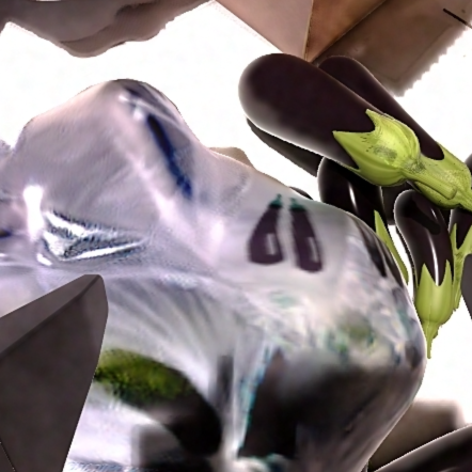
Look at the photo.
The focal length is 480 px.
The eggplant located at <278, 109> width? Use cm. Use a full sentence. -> The physical width of the eggplant located at <278, 109> comes out to 6.0 cm.
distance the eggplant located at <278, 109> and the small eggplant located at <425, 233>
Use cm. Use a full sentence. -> The eggplant located at <278, 109> and the small eggplant located at <425, 233> are 18.1 cm apart.
